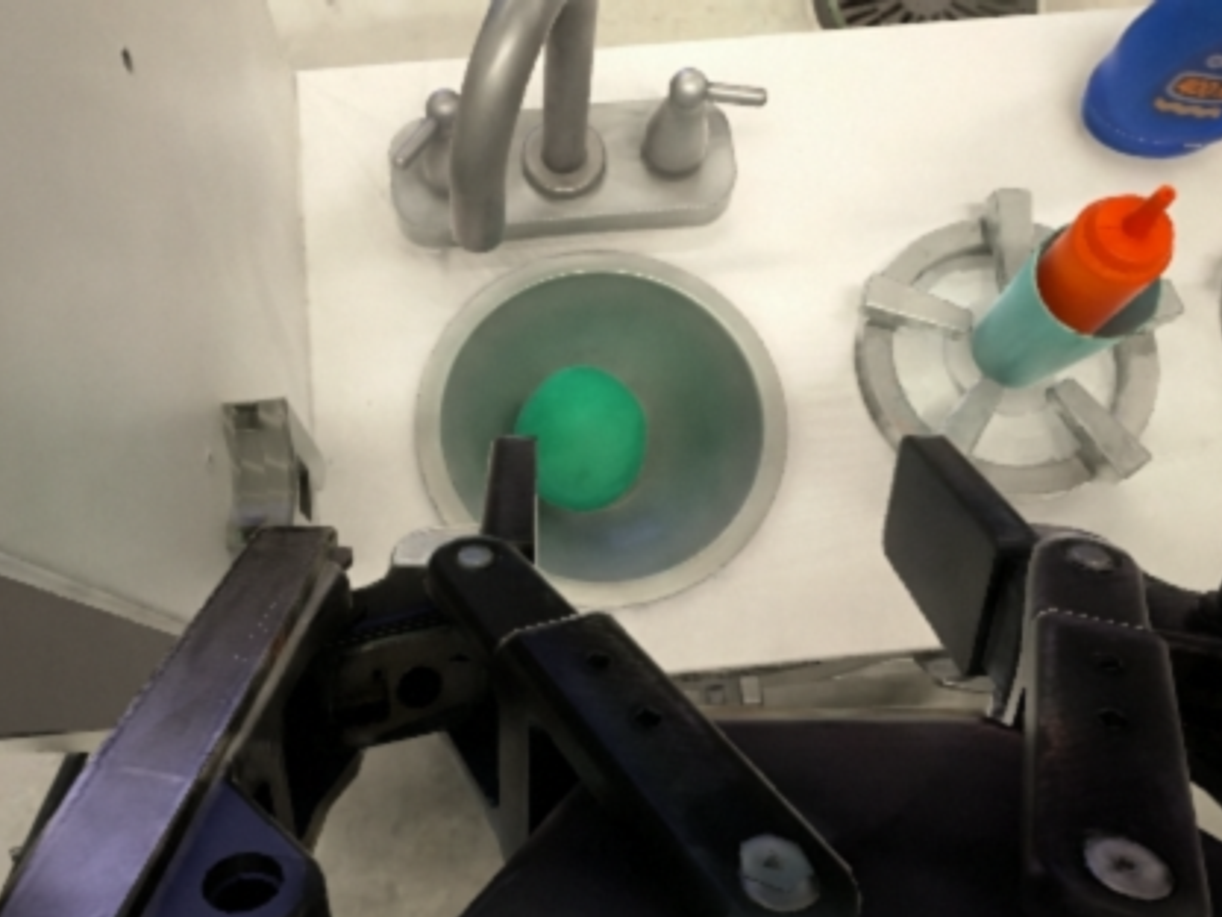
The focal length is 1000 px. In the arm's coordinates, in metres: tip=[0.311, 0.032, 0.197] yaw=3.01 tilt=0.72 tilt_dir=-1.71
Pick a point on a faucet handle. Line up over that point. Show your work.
Faucet handle: at (671, 119)
Where the gripper would land: (597, 641)
Gap right in the picture: about 0.029 m
Gap up in the picture: about 0.216 m
Picture right, in the arm's axes = (cos(yaw), sin(yaw)) = (cos(3.01), sin(3.01)) = (-0.991, 0.131)
Picture up, in the arm's axes = (-sin(yaw), cos(yaw)) = (-0.131, -0.991)
Move = gap right * picture right + gap up * picture up = 0.029 * (-0.991, 0.131) + 0.216 * (-0.131, -0.991) = (-0.057, -0.210) m
Goal = tip + move = (0.311, 0.032) + (-0.057, -0.210) = (0.254, -0.178) m
Distance to move = sqrt((-0.057)^2 + (-0.210)^2) = 0.218 m
Lined up before the move (within 0.02 m)? 0.218 >= 0.02, so no
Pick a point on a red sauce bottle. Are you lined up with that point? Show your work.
Red sauce bottle: at (1056, 268)
Where the gripper would land: (597, 641)
Gap right in the picture: about 0.162 m
Gap up in the picture: about 0.129 m
Picture right, in the arm's axes = (cos(yaw), sin(yaw)) = (cos(3.01), sin(3.01)) = (-0.991, 0.131)
Picture up, in the arm's axes = (-sin(yaw), cos(yaw)) = (-0.131, -0.991)
Move = gap right * picture right + gap up * picture up = 0.162 * (-0.991, 0.131) + 0.129 * (-0.131, -0.991) = (-0.177, -0.107) m
Goal = tip + move = (0.311, 0.032) + (-0.177, -0.107) = (0.134, -0.075) m
Distance to move = sqrt((-0.177)^2 + (-0.107)^2) = 0.207 m
Lined up (within 0.02 m)? 0.207 >= 0.02, so no
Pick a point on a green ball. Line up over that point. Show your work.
Green ball: at (577, 424)
Where the gripper would land: (597, 641)
Gap right in the picture: about -0.009 m
Gap up in the picture: about 0.097 m
Picture right, in the arm's axes = (cos(yaw), sin(yaw)) = (cos(3.01), sin(3.01)) = (-0.991, 0.131)
Picture up, in the arm's axes = (-sin(yaw), cos(yaw)) = (-0.131, -0.991)
Move = gap right * picture right + gap up * picture up = -0.009 * (-0.991, 0.131) + 0.097 * (-0.131, -0.991) = (-0.004, -0.097) m
Goal = tip + move = (0.311, 0.032) + (-0.004, -0.097) = (0.307, -0.065) m
Distance to move = sqrt((-0.004)^2 + (-0.097)^2) = 0.097 m
Lined up before the move (within 0.02 m)? 0.097 >= 0.02, so no
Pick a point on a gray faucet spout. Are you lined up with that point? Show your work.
Gray faucet spout: at (565, 119)
Where the gripper would land: (597, 641)
Gap right in the picture: about -0.016 m
Gap up in the picture: about 0.207 m
Picture right, in the arm's axes = (cos(yaw), sin(yaw)) = (cos(3.01), sin(3.01)) = (-0.991, 0.131)
Picture up, in the arm's axes = (-sin(yaw), cos(yaw)) = (-0.131, -0.991)
Move = gap right * picture right + gap up * picture up = -0.016 * (-0.991, 0.131) + 0.207 * (-0.131, -0.991) = (-0.011, -0.207) m
Goal = tip + move = (0.311, 0.032) + (-0.011, -0.207) = (0.300, -0.175) m
Distance to move = sqrt((-0.011)^2 + (-0.207)^2) = 0.207 m
Lined up (within 0.02 m)? 0.207 >= 0.02, so no
